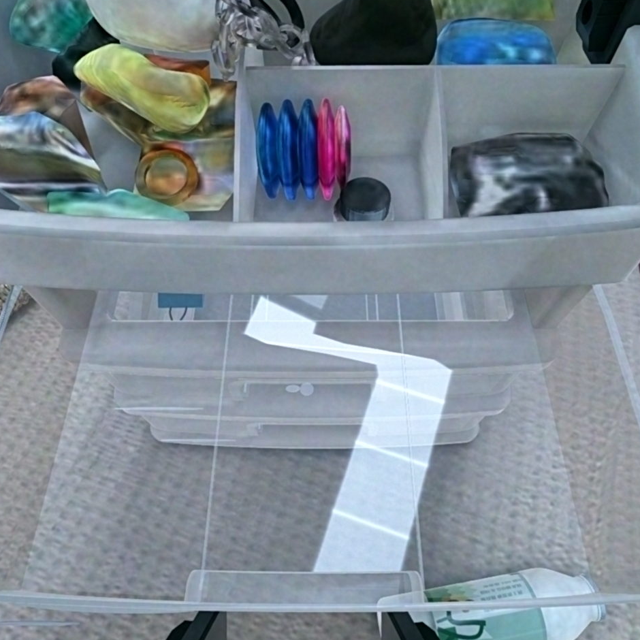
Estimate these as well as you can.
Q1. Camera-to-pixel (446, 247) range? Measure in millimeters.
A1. 133 millimeters

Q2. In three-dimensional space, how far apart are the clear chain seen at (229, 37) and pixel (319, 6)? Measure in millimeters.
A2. 50 millimeters

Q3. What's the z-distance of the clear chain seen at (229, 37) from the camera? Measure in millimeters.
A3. 143 millimeters

